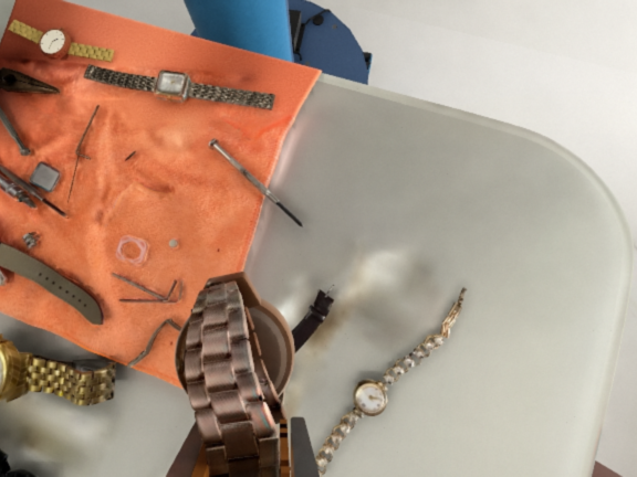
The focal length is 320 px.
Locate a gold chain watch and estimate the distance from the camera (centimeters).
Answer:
(365,402), 22.3 centimeters

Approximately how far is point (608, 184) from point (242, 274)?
1.328 m

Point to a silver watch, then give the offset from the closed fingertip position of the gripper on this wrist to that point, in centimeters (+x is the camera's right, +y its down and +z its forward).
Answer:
(168, 89), offset (-10.4, -18.1, 15.7)

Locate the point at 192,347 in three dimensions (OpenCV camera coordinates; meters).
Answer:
(-0.032, 0.028, 0.076)

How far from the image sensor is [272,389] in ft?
0.295

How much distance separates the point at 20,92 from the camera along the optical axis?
242 millimetres

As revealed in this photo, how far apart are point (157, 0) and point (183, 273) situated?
1366 millimetres

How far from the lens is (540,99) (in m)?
1.112

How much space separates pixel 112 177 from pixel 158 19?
122.6cm

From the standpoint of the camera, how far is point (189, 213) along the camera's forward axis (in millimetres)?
240

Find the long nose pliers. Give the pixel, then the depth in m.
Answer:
[9, 84], 0.238 m

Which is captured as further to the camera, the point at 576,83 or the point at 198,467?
the point at 576,83

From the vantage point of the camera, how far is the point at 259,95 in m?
0.251

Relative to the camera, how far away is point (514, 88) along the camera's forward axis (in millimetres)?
1114

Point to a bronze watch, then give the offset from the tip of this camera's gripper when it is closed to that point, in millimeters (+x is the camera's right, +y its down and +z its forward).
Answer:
[236, 356], offset (0, -31, -14)

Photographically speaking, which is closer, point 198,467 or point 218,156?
point 198,467

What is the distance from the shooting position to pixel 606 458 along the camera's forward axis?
97.7 centimetres

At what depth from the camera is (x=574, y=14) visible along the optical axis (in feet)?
3.793

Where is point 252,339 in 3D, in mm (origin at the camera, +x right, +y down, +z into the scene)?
(-21, 31, 94)

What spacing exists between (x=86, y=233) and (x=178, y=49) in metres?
0.175

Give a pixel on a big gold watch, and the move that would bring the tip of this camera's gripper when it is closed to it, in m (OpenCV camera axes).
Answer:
[85, 387], offset (-0.145, 0.046, 0.114)

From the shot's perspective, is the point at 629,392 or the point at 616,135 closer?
the point at 629,392
